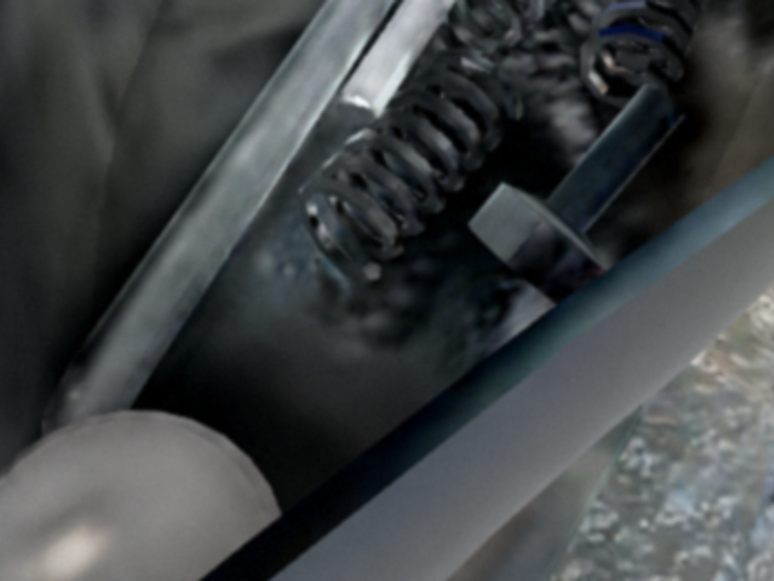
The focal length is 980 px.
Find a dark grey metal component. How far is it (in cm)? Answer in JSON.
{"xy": [535, 245], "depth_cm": 13.1}
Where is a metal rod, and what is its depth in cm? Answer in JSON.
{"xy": [409, 34], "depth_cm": 15.0}
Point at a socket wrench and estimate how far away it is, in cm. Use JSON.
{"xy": [118, 351], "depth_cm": 13.0}
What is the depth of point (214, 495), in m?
0.10
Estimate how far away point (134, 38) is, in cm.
16.4
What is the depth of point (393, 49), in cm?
14.8
